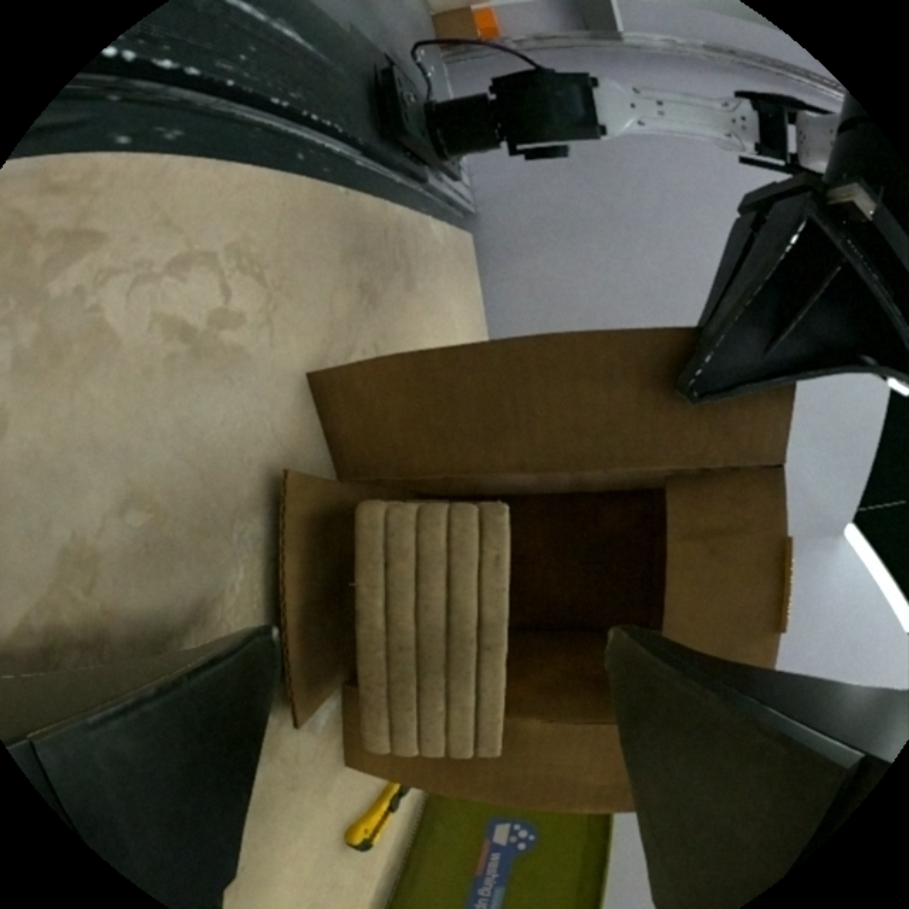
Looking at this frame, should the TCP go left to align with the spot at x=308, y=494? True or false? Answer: True
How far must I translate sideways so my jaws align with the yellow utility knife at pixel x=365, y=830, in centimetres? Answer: Left by 5.1 cm
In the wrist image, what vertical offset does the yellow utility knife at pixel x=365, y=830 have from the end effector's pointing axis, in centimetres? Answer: Down by 16.1 cm
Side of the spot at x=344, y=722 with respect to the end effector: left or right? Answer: Left
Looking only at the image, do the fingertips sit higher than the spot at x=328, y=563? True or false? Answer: False
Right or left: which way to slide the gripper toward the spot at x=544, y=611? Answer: Right
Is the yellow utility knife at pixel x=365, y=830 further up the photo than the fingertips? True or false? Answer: False
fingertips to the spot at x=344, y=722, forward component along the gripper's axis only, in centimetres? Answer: Approx. 8.4 cm
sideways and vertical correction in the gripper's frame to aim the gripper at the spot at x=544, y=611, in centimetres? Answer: Right by 7.2 cm, then down by 3.6 cm
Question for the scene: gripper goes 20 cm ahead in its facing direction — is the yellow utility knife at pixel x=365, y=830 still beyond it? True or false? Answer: False
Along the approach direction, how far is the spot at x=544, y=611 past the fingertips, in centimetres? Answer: Approx. 18.5 cm
